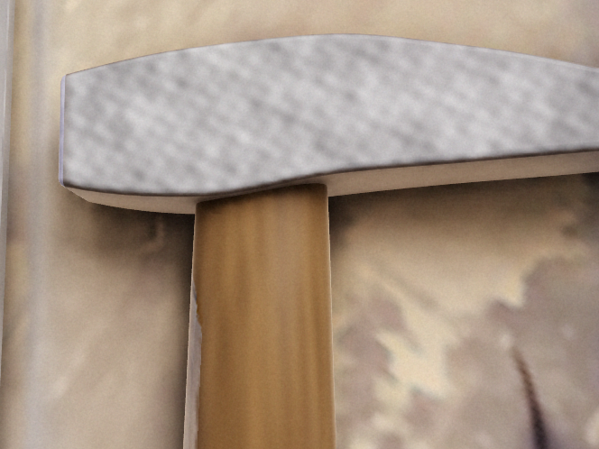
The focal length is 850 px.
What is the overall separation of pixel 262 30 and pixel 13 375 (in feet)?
0.29

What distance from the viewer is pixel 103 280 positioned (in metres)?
0.17

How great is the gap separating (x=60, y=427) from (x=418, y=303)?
0.254ft

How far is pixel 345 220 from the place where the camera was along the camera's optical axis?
0.18m

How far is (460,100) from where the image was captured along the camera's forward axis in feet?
0.50

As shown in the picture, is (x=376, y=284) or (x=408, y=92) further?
(x=376, y=284)

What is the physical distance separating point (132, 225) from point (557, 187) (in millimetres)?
88

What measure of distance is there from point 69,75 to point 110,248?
0.125 ft

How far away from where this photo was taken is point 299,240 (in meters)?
0.15

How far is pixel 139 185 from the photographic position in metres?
0.15

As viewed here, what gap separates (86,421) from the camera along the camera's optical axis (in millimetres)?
171

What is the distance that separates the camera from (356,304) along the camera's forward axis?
17.4 cm

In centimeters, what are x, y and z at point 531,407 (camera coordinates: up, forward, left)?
(-3.7, 17.2, -4.6)

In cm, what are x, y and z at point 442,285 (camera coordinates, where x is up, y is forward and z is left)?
(-1.2, 17.5, -2.9)

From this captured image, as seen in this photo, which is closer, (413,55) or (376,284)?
(413,55)

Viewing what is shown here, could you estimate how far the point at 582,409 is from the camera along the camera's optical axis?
172mm

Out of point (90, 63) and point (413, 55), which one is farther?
point (90, 63)

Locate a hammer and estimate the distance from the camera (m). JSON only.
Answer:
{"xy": [296, 115], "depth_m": 0.152}
